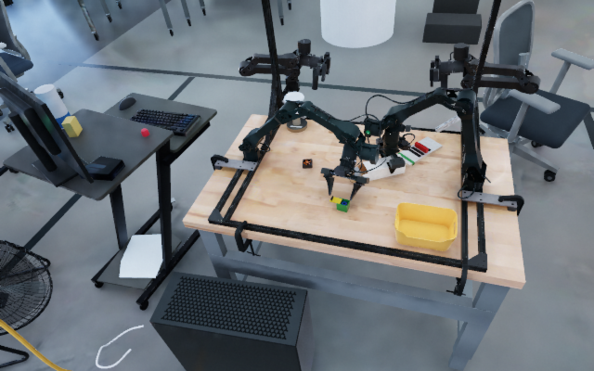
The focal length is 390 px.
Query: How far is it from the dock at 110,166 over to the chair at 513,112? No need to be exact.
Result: 2.3 m
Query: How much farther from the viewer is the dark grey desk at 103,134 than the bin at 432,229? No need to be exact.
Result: 0.4 m
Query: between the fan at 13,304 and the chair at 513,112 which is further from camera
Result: The chair
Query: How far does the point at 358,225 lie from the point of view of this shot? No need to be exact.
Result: 1.4 m
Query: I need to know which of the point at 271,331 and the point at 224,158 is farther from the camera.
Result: The point at 224,158
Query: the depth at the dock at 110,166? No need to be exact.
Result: 1.5 m
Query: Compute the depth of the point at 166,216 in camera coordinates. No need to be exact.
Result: 2.0 m
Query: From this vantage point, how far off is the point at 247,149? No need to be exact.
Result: 1.6 m
